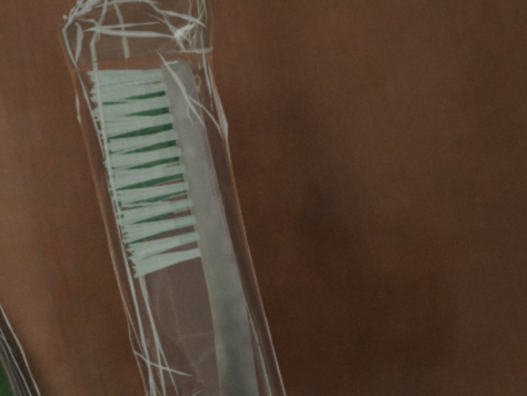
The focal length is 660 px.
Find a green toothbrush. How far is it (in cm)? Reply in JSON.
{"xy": [186, 327], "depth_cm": 9.5}
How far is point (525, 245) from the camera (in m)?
0.139
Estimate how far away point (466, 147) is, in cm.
13.7
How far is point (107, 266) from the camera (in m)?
0.138
